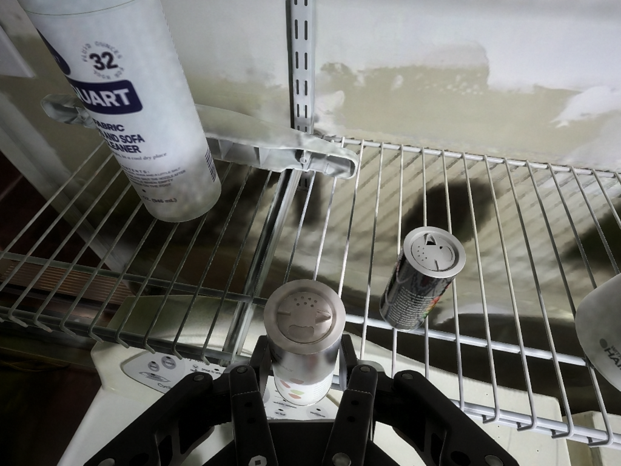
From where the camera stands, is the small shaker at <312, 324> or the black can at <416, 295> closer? the small shaker
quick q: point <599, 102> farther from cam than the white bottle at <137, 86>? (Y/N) Y
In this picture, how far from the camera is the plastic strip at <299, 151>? 406 millimeters
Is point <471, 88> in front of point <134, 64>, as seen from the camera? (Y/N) N
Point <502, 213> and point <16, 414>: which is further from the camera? point <16, 414>
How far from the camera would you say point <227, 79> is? 428 millimeters
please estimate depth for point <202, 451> 482 millimeters
